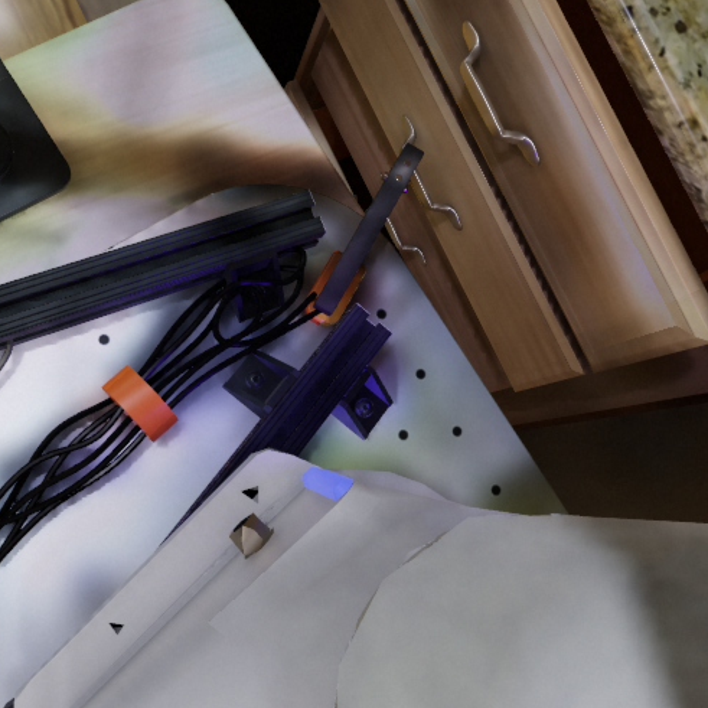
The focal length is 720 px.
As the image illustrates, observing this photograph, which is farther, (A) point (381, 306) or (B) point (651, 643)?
(A) point (381, 306)

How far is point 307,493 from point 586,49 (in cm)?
54.7

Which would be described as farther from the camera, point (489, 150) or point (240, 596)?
point (489, 150)

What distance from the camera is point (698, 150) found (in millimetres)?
476

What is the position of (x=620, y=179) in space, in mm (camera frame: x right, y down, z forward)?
(186, -122, 522)

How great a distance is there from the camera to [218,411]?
36.5 centimetres

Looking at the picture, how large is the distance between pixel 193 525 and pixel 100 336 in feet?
0.374

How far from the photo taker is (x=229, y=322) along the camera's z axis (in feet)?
1.232

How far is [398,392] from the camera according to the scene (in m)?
0.395

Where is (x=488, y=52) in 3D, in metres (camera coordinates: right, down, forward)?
(0.105, -0.237, 0.584)

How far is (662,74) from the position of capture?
478 mm

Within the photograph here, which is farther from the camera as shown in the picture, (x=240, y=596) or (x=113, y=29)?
(x=113, y=29)

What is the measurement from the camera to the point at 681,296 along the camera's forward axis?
1.700ft

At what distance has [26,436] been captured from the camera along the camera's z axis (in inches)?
13.26

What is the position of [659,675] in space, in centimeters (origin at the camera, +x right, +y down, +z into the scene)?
(4.7, 5.0, 11.3)

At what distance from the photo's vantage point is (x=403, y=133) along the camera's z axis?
0.752 meters

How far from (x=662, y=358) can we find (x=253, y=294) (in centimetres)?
41.7

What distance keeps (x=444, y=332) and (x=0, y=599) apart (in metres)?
0.265

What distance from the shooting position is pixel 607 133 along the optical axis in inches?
20.45

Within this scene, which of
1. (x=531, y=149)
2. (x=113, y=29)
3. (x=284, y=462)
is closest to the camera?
(x=284, y=462)

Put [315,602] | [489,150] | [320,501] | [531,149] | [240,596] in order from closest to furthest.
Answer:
1. [315,602]
2. [240,596]
3. [320,501]
4. [531,149]
5. [489,150]

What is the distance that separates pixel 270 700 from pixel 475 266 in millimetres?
582

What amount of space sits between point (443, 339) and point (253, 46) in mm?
201
